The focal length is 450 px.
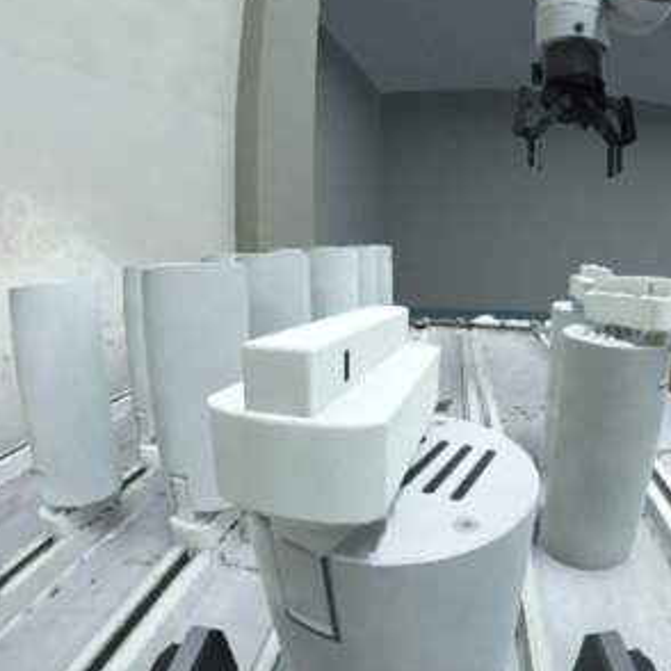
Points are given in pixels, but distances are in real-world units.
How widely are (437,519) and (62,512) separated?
1.110 ft

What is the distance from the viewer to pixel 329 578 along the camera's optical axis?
0.079m

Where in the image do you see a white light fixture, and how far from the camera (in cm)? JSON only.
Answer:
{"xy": [391, 619], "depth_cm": 7.8}

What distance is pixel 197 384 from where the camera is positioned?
280 mm

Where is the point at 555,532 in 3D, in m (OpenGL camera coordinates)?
(0.149, -0.137, -0.266)

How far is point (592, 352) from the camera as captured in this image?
0.756ft

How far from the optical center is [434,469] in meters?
0.107

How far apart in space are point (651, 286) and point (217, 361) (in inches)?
10.64

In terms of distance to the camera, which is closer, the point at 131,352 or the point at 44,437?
the point at 44,437

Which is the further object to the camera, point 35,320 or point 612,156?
point 612,156

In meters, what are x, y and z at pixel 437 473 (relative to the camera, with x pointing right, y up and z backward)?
(0.024, -0.034, -0.105)

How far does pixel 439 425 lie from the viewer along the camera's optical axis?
0.438 ft

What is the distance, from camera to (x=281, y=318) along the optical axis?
16.63 inches

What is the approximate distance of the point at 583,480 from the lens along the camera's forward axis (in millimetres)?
243

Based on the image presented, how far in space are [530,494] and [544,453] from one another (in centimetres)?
34.5

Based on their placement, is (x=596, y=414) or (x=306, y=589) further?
(x=596, y=414)

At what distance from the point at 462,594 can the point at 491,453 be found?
0.044m

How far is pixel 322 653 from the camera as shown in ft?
0.286
